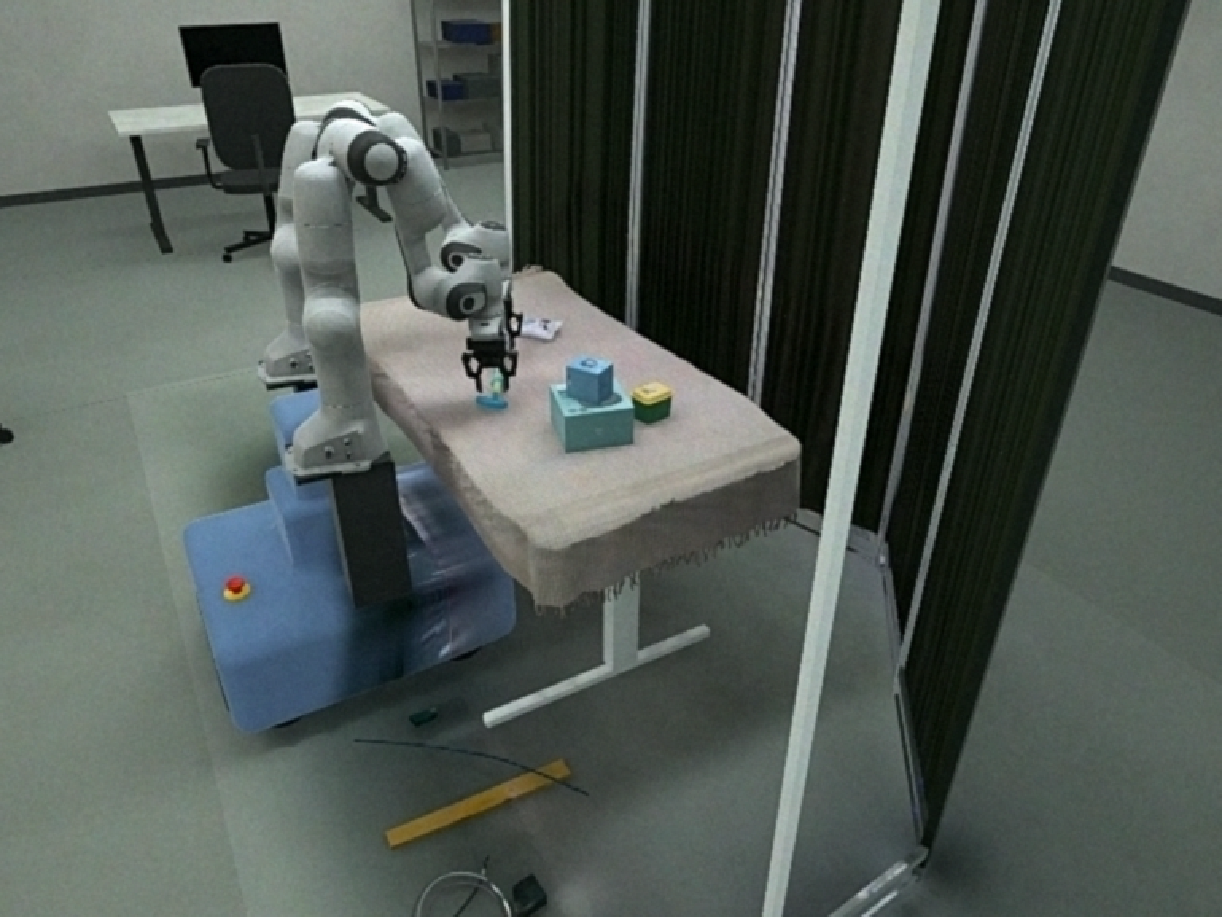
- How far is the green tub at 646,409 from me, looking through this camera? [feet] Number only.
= 7
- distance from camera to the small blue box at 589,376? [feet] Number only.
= 6
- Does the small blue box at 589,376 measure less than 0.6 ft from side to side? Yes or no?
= yes
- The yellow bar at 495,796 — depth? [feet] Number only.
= 7
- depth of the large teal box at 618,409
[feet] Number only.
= 7
